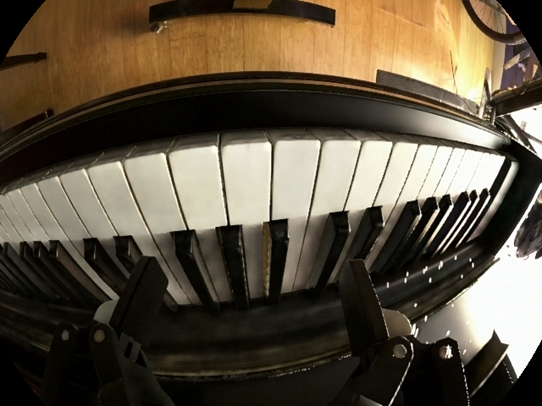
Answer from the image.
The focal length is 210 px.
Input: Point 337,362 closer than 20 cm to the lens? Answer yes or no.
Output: yes
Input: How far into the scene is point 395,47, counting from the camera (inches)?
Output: It's 26.3 in away.
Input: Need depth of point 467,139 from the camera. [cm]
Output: It's roughly 13.6 cm from the lens.
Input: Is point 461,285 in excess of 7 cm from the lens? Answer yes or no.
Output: yes
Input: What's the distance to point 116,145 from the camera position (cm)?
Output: The depth is 9.0 cm.
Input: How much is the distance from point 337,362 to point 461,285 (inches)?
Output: Best guess: 7.7 in.
